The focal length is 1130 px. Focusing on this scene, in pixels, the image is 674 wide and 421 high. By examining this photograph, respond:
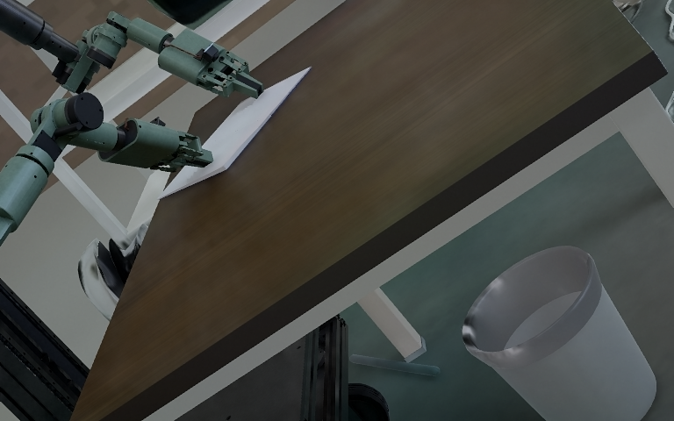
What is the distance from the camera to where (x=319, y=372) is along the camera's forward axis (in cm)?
233.2

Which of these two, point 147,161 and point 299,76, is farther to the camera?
point 299,76

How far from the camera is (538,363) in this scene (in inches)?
73.16

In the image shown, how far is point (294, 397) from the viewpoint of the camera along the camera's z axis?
200.6cm

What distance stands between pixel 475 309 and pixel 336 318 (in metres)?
0.45

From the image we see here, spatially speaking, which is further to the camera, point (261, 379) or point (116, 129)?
point (261, 379)

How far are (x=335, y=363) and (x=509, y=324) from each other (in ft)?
1.23

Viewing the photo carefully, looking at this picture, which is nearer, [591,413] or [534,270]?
[591,413]

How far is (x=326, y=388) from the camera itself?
2.18m

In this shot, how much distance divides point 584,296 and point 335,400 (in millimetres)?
539

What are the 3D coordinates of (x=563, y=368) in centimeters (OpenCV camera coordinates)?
(37.2, 26.0, 186.2)

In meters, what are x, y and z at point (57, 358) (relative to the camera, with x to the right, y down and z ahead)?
(-0.551, 0.292, 2.238)

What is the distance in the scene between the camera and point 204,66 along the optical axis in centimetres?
216.2

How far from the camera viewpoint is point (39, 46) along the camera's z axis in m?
2.46

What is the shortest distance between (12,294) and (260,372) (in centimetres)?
50.1

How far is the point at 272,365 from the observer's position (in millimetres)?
2179

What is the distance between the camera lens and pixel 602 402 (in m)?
1.90
